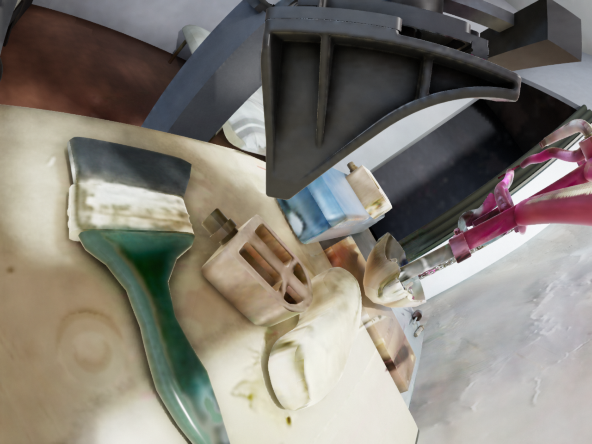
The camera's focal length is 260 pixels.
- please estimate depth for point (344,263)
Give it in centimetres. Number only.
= 35.7
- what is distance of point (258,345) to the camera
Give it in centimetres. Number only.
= 17.7
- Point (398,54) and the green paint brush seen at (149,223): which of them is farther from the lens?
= green paint brush seen at (149,223)
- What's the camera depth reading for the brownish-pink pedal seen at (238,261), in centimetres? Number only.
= 16.1
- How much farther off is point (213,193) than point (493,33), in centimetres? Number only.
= 13.2
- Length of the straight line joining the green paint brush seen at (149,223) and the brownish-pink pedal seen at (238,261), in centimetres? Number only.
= 6.1
